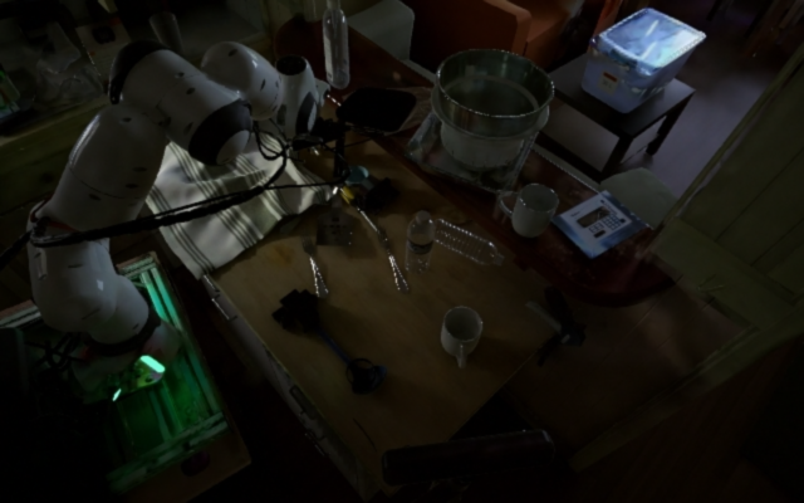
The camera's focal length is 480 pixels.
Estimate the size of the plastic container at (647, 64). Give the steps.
True size ~ 55.7 cm
Opposite edges: (600, 99), (666, 14)
Size in the image = sqrt((666 - 600)**2 + (99 - 14)**2) = 108 px
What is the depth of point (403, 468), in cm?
46.6
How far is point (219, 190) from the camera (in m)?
1.288
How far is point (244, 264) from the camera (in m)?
1.185
